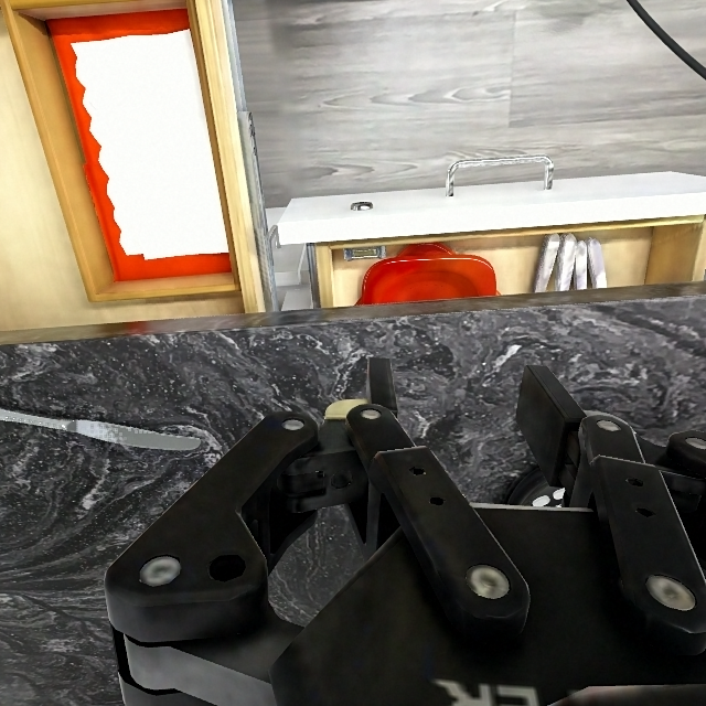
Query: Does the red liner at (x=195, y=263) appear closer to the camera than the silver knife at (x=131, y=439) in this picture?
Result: No.
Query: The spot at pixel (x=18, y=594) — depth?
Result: It's 55.4 cm away.
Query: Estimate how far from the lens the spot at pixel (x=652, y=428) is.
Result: The depth is 49.0 cm.
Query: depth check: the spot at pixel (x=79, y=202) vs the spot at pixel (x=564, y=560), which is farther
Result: Farther: the spot at pixel (x=79, y=202)
